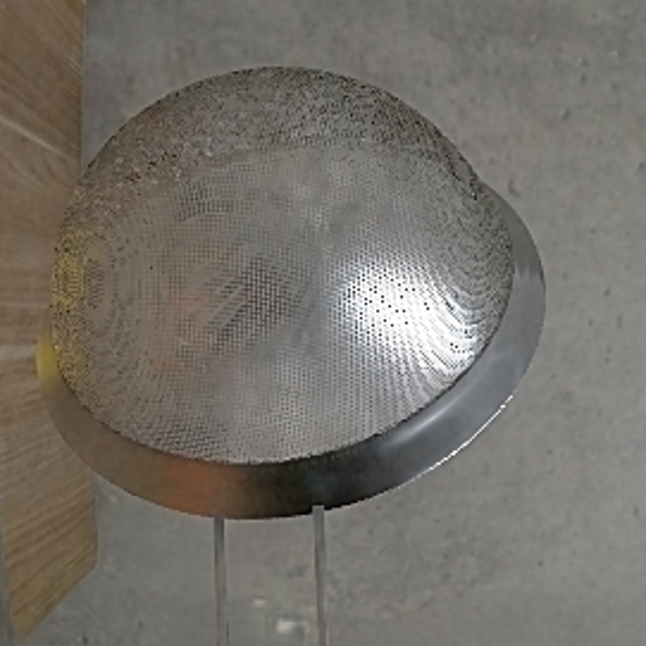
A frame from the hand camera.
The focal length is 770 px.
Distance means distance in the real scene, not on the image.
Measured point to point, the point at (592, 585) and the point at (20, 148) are 66.1 cm apart.
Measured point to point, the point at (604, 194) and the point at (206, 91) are 62.0 cm apart.
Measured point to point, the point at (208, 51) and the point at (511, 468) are 49.5 cm apart.
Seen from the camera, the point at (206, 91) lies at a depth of 16.6 cm.
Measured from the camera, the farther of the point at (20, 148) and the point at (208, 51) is the point at (208, 51).
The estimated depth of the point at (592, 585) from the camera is 70.8 cm.
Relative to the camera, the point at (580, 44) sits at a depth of 70.2 cm.
